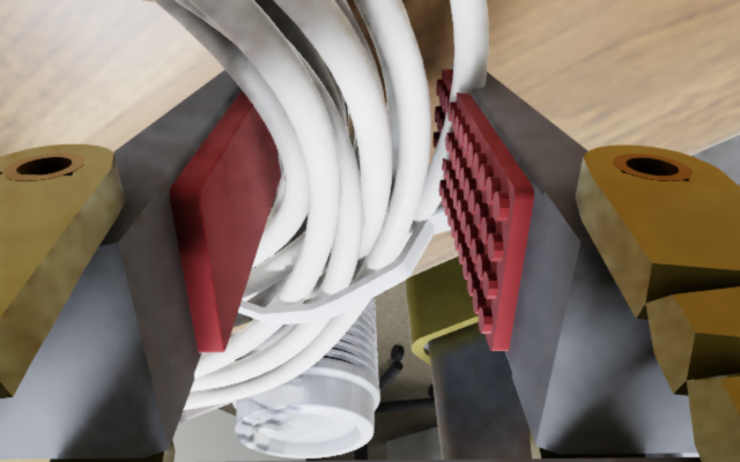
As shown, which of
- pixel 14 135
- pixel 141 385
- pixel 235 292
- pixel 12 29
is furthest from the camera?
pixel 14 135

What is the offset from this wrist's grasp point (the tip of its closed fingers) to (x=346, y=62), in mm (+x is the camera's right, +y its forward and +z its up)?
(0, -38, 0)

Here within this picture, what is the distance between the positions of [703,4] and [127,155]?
0.427ft

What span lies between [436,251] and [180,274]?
0.140 metres

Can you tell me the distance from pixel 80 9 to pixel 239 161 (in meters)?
0.079

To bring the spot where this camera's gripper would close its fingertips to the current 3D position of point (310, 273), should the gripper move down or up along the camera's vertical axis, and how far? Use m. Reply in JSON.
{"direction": "down", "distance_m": 0.028}

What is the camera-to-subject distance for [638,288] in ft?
0.110

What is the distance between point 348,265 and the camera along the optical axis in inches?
4.03

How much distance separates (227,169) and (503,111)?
0.038 meters

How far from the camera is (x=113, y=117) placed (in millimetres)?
144

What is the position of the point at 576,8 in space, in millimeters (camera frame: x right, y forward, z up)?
(47, 126, 51)

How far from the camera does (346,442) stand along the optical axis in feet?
3.361

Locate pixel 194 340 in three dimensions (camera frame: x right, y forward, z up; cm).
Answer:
(-2.0, 6.3, -1.3)

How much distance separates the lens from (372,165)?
85 millimetres

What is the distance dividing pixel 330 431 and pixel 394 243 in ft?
3.240

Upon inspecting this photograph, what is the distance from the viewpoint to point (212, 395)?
0.142 m

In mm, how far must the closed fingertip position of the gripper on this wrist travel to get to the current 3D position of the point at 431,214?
23

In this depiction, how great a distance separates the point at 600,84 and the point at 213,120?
0.109 m

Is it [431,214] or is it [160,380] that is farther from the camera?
[431,214]

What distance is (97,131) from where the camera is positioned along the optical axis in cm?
14.7

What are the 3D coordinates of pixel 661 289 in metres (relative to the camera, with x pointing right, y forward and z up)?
(0.017, 0.032, -0.003)

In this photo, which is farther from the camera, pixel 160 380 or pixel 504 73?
pixel 504 73

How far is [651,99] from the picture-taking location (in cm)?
14.6

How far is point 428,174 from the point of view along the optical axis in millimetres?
101

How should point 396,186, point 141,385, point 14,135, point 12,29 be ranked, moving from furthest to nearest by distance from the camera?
point 14,135 → point 12,29 → point 396,186 → point 141,385

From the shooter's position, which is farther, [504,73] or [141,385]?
[504,73]

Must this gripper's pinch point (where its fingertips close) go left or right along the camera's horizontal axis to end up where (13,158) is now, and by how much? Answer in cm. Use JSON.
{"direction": "left", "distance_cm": 2.7}
